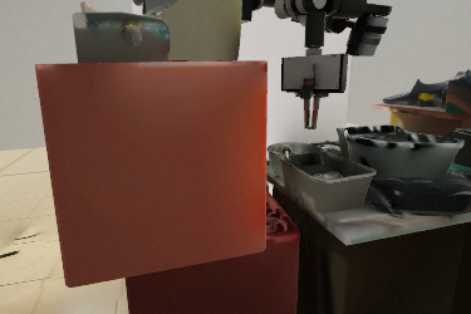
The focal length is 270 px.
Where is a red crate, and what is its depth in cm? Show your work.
Position in the image: (180, 201)
Edge pixels: (50, 175), (265, 170)
Span in pixels = sqrt((265 - 50)^2 + (175 - 170)^2) = 215 px
Actual span ≈ 25.9 cm
Depth = focal length * actual span / span in pixels = 270 * 25.9 / 215 = 32.5 cm
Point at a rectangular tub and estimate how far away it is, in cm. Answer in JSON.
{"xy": [348, 199], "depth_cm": 48.5}
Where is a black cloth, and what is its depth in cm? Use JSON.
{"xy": [457, 186], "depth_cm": 47.9}
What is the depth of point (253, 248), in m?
0.380
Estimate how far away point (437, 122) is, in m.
1.285
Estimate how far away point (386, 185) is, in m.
0.492
